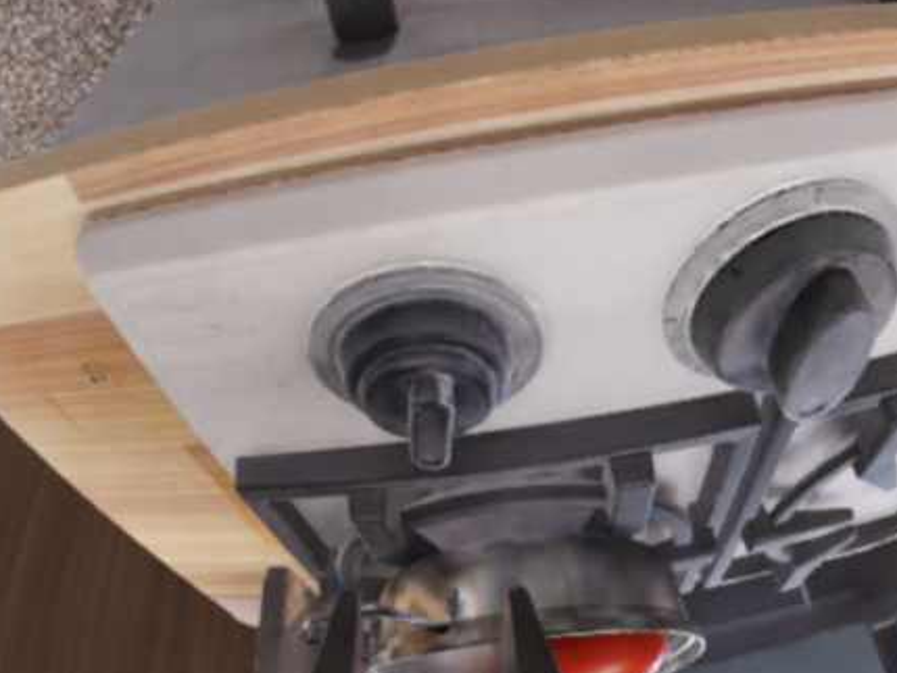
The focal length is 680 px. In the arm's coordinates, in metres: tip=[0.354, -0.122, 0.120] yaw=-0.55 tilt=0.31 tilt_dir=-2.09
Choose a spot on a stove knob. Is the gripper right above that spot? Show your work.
Stove knob: pixel (389, 374)
Going straight down, the gripper lands at: (428, 432)
Error right in the image ≈ -0.007 m
Error up in the image ≈ 0.007 m
Image right, in the arm's axes = (cos(yaw), sin(yaw)) = (cos(-0.55), sin(-0.55)) = (0.853, -0.523)
Image up, in the arm's axes = (-sin(yaw), cos(yaw)) = (0.523, 0.853)
Move = error right · image right + error up · image up = -0.007 · (0.853, -0.523) + 0.007 · (0.523, 0.853) = (-0.002, 0.010) m
Goal = tip + move = (0.354, -0.122) + (-0.002, 0.010) = (0.352, -0.112) m
Length of the move = √((-0.002)² + 0.010²) = 0.010 m
Lined up (within 0.02 m)? 0.010 < 0.02, so yes
